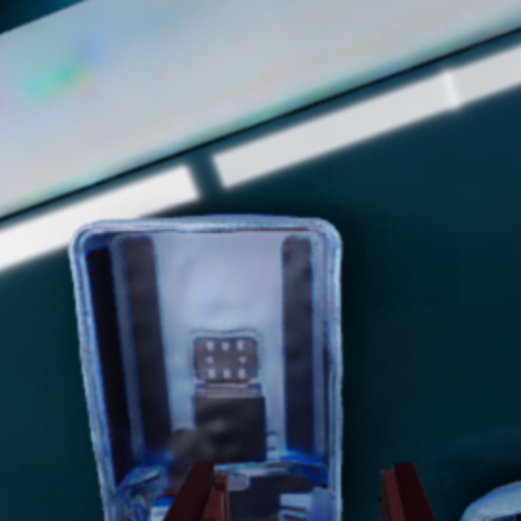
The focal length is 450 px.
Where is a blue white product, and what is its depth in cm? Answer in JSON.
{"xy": [201, 324], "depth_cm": 12.6}
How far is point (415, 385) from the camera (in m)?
0.133
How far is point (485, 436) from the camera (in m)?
0.136
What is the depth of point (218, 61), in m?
0.109
